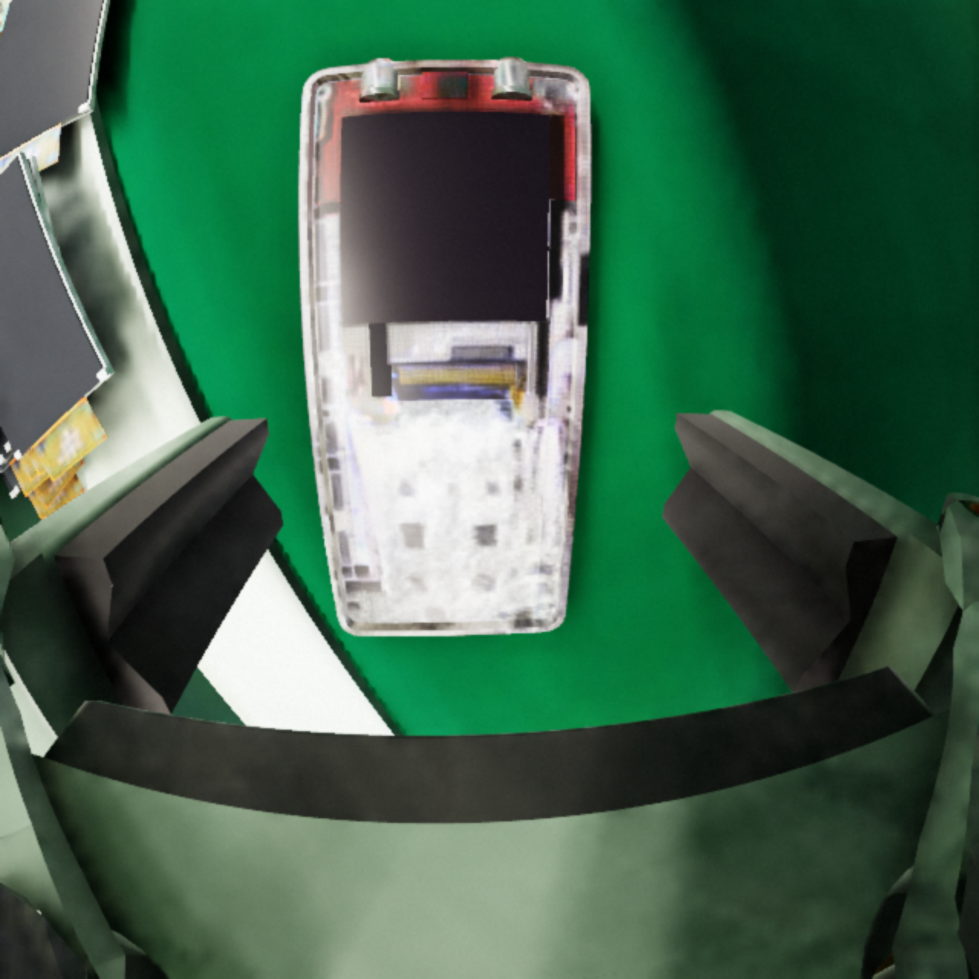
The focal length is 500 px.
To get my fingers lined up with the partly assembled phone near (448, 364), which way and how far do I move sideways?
Left: 0.2 in.
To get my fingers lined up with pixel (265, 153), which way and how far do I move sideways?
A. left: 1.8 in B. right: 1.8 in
A
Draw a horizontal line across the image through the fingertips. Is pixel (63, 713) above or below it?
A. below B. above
A
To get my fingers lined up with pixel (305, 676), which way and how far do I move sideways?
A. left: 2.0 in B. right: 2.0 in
A
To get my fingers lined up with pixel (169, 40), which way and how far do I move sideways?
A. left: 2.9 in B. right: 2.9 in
A
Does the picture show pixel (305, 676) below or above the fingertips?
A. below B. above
A
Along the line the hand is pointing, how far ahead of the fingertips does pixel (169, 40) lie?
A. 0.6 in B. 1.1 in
A
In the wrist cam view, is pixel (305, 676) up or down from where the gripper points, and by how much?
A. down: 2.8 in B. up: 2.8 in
A
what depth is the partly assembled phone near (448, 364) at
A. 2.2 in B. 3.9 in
B
